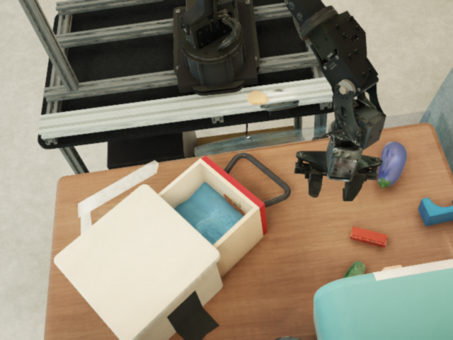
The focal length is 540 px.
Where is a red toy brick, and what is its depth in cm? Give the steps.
Location: (362, 236)
Opposite edges: (351, 232), (386, 241)
Size in the image = sqrt((386 - 351)**2 + (241 - 232)**2) = 36 px
Real size ~ 4.8 cm
Distance from the camera = focal length * real size / size in the image = 540 * 4.8 / 36 = 72.0 cm
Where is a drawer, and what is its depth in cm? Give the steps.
Location: (239, 195)
Opposite edges: (196, 162), (261, 239)
Size in the image = sqrt((261 - 196)**2 + (239 - 162)**2) = 101 px
Real size ~ 14.0 cm
Distance from the camera = focal length * real size / size in the image = 540 * 14.0 / 101 = 74.9 cm
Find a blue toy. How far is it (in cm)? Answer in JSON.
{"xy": [444, 214], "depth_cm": 72.9}
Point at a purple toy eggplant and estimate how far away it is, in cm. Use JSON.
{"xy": [389, 176], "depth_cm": 76.7}
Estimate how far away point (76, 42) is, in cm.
104.2
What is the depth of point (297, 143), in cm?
85.0
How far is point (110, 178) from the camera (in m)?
0.853
